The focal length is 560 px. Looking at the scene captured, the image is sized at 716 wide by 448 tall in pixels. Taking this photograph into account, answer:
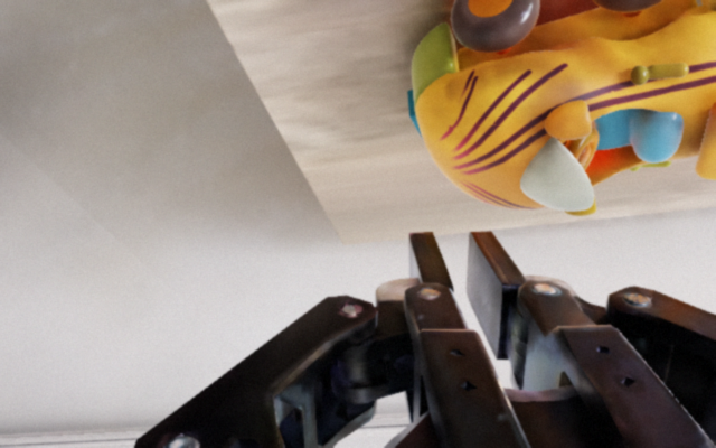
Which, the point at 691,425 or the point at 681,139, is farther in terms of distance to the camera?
the point at 681,139

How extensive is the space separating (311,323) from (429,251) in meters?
0.050

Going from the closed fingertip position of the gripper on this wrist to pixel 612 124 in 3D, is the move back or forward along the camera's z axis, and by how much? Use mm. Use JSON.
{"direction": "forward", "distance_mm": 25}

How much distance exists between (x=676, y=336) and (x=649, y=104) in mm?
94

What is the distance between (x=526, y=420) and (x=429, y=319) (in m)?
0.030

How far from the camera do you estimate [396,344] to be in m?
0.122

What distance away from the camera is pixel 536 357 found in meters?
0.116

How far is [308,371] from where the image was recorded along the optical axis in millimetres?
104

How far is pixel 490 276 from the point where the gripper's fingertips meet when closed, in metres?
0.029

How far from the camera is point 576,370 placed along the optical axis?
0.095 meters

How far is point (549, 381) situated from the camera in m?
0.108

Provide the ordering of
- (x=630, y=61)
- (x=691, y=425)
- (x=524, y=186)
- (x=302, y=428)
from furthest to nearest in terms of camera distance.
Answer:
1. (x=524, y=186)
2. (x=630, y=61)
3. (x=302, y=428)
4. (x=691, y=425)

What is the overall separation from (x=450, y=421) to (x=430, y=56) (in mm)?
150

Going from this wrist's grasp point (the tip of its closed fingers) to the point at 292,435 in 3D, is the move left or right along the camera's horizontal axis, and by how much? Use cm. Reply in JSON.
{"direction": "left", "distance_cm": 4.1}

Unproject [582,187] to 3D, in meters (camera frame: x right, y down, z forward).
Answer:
(0.076, -0.012, 0.189)

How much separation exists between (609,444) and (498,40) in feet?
0.438

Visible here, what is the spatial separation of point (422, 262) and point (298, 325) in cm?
4.6

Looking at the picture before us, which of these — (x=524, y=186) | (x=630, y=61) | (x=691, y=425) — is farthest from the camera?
(x=524, y=186)

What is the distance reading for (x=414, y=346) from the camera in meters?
0.111

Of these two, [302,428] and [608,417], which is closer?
[608,417]

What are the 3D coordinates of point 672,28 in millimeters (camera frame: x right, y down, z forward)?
(98, -61, 173)

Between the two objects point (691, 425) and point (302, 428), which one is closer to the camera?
point (691, 425)

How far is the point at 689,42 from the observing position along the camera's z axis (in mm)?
168

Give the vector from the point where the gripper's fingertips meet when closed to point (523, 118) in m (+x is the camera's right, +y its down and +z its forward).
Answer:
(0.025, -0.046, 0.005)

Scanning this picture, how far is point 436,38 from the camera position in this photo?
0.201 metres

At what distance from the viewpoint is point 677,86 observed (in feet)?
0.566

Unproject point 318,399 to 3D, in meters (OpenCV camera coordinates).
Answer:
(-0.009, 0.038, 0.121)
